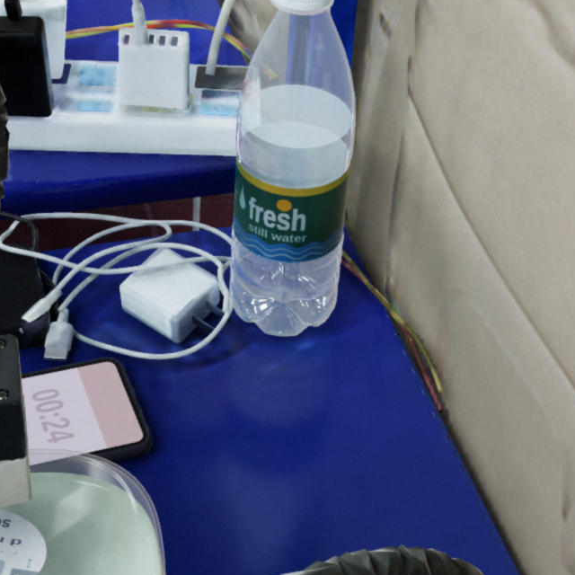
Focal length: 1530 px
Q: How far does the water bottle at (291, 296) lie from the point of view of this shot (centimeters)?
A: approximately 85.1 cm
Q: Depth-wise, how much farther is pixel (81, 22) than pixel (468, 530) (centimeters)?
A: approximately 34.7 cm
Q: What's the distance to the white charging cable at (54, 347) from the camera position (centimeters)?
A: approximately 85.4 cm
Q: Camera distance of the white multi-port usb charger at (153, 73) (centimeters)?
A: approximately 97.6 cm
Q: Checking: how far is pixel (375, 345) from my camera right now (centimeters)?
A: approximately 88.0 cm
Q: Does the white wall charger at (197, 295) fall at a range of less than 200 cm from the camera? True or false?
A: true
